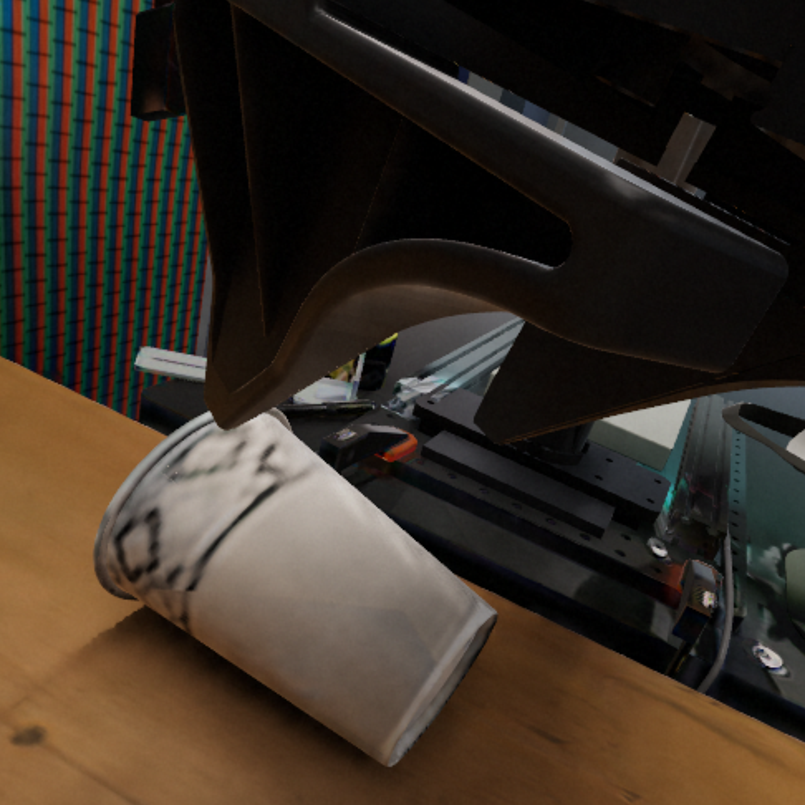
1. i need the depth for the white paper cup
(Unit: mm)
The white paper cup lies at roughly 174mm from the camera.
2. How much is the width of the white paper cup in mm?
The physical width of the white paper cup comes out to 58mm.
3. Find the depth of the white bracket at x=192, y=371. (Unit: mm)
The z-distance from the camera to the white bracket at x=192, y=371 is 543mm.
4. In the real world, how long is the white paper cup in mm?
The longest side of the white paper cup is approximately 114mm.
